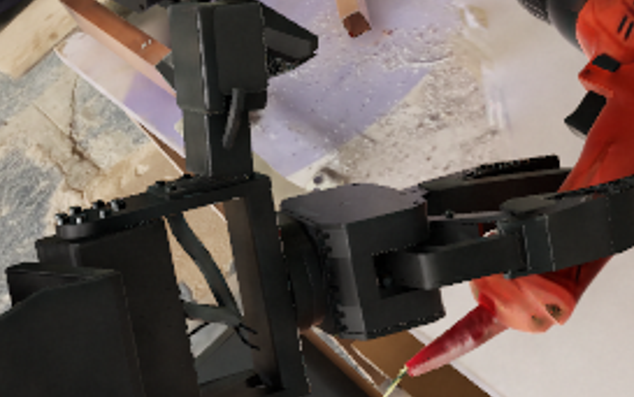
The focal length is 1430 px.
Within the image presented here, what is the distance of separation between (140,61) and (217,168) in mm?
510

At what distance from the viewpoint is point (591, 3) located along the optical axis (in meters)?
0.74

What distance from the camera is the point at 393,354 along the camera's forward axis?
4.809ft

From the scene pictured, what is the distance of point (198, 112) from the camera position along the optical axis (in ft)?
1.98

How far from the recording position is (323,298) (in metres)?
0.62

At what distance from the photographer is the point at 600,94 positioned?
72.5cm

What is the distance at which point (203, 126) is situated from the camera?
596 millimetres

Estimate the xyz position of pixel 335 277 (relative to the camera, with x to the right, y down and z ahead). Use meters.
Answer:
(0.008, 0.033, 0.610)

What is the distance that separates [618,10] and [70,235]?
1.010ft

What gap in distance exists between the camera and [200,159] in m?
0.60

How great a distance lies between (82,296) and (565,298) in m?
0.24

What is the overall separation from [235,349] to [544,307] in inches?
27.33

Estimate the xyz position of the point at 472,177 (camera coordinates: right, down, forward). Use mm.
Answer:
(77, -10, 707)

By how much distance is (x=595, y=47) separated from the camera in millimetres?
734
